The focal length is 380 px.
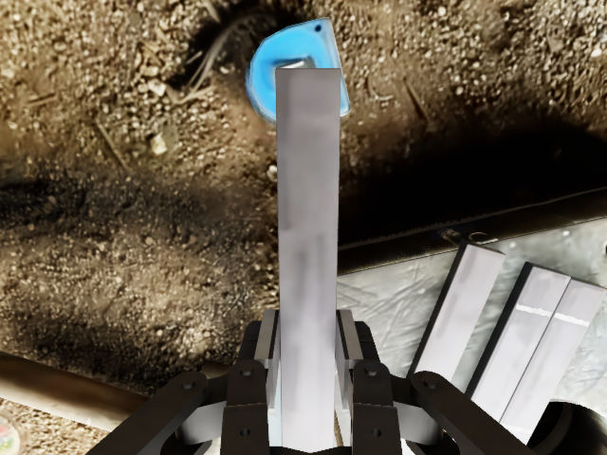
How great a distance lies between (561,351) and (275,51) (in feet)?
0.858

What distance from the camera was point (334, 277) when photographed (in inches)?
6.36

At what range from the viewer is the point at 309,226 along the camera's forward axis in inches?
6.15

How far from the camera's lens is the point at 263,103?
9.93 inches

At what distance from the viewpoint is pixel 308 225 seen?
156mm

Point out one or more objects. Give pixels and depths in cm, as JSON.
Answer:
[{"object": "metal bar", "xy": [519, 419], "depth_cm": 25.3}]

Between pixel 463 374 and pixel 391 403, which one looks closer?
pixel 391 403

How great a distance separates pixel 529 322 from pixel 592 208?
0.284ft

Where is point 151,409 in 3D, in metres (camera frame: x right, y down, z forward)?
(-0.044, 0.053, 0.112)

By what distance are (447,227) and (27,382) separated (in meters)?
0.343

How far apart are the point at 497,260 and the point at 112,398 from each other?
0.996 ft

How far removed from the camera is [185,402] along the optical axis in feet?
0.376

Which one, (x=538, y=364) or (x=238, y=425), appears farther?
(x=538, y=364)

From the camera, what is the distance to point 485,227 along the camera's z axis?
26.0 cm

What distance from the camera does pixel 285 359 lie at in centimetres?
17.0

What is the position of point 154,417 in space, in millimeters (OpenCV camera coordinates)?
(-43, 54, 109)

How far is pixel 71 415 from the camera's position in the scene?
0.989 feet

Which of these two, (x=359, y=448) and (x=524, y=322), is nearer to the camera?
(x=359, y=448)
